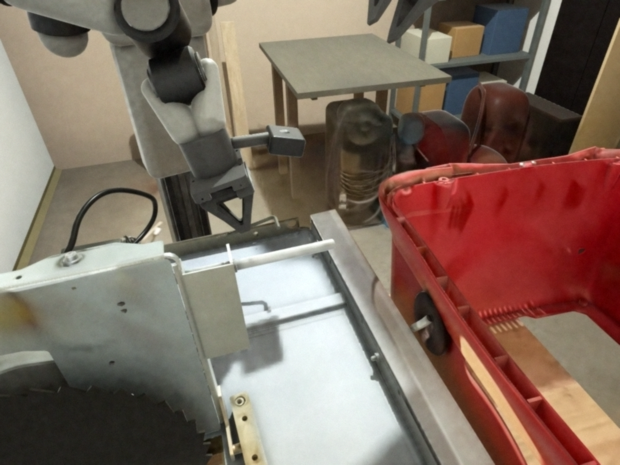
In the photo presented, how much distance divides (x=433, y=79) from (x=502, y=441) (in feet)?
5.451

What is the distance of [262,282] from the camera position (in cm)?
60.0

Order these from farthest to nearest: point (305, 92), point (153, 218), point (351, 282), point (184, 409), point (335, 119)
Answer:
1. point (335, 119)
2. point (305, 92)
3. point (153, 218)
4. point (351, 282)
5. point (184, 409)

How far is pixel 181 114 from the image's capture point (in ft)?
1.485

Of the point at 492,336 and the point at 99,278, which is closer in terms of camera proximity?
the point at 99,278

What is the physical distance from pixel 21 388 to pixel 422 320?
0.379 m

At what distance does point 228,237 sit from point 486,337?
0.412 meters

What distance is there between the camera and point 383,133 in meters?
2.015

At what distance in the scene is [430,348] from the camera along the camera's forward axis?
1.564 ft

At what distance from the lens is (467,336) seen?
0.369m

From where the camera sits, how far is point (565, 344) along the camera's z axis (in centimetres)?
167.5

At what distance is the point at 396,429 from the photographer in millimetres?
425

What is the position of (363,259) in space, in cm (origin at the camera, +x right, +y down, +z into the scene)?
(7.4, 3.8, 58.6)

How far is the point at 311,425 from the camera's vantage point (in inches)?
16.99

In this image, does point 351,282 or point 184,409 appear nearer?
point 184,409

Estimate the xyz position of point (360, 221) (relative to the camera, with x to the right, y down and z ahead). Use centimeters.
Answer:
(27.4, -6.2, 228.4)

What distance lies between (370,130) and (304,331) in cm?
160.4

